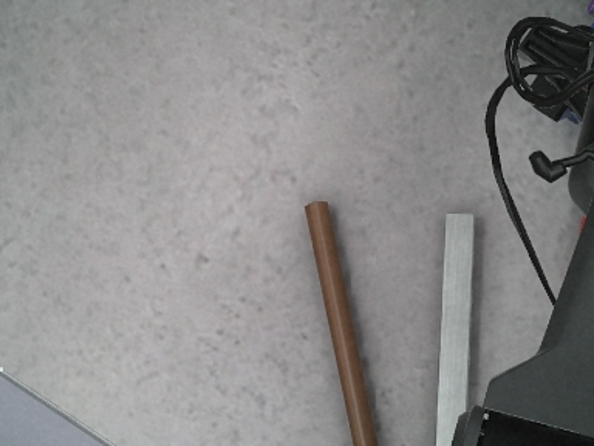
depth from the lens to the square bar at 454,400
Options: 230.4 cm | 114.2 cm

114.2 cm

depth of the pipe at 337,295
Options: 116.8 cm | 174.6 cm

116.8 cm

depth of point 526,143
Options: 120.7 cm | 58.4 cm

120.7 cm

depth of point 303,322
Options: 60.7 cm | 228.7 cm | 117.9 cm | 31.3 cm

117.9 cm

